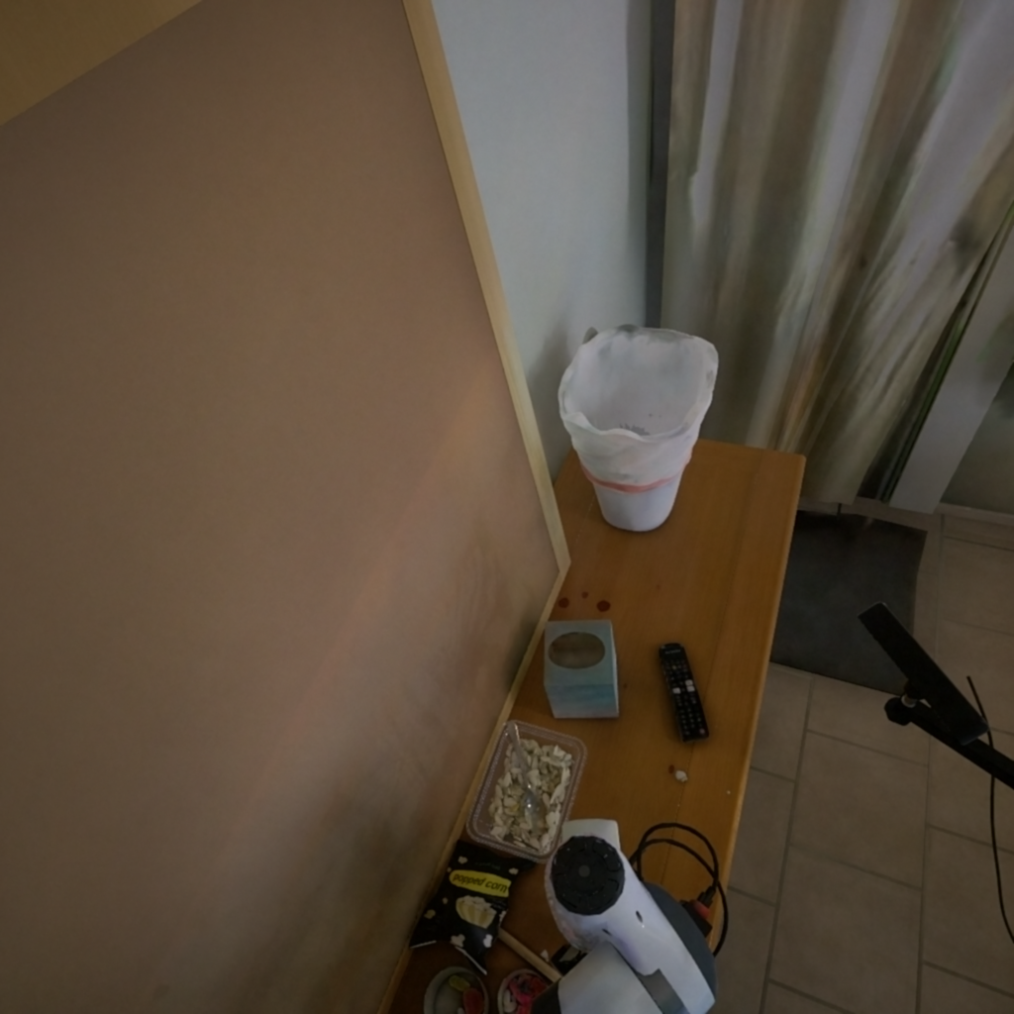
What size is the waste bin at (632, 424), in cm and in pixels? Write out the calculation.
Physical size ≈ 33.2 cm
Edges: (597, 498), (658, 328)
Size in pixels = √((658 − 597)² + (498 − 328)²) = 181 px
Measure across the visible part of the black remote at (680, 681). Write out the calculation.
Physical size ≈ 17.3 cm
Edges: (670, 642), (696, 741)
Size in pixels = √((696 − 670)² + (741 − 642)²) = 102 px
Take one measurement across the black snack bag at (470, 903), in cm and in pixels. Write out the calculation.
Physical size ≈ 10.1 cm
Edges: (437, 889), (502, 918)
Size in pixels = √((502 − 437)² + (918 − 889)²) = 71 px
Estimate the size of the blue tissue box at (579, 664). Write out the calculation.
Physical size ≈ 16.7 cm
Edges: (578, 621), (581, 717)
Size in pixels = √((581 − 578)² + (717 − 621)²) = 96 px
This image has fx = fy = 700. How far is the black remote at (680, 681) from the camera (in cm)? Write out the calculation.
Distance = focal length × physical size ÷ size in pixels = 700 × 17.3 ÷ 102 = 118.7 cm
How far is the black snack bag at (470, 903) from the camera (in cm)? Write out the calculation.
Distance = focal length × physical size ÷ size in pixels = 700 × 10.1 ÷ 71 = 99.6 cm
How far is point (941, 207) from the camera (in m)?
1.595
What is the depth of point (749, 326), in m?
2.012
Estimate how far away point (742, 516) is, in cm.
139.4
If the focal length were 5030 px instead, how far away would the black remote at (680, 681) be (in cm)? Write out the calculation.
Distance = focal length × physical size ÷ size in pixels = 5030 × 17.3 ÷ 102 = 853.1 cm
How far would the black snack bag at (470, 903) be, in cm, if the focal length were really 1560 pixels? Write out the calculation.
Distance = focal length × physical size ÷ size in pixels = 1560 × 10.1 ÷ 71 = 221.9 cm
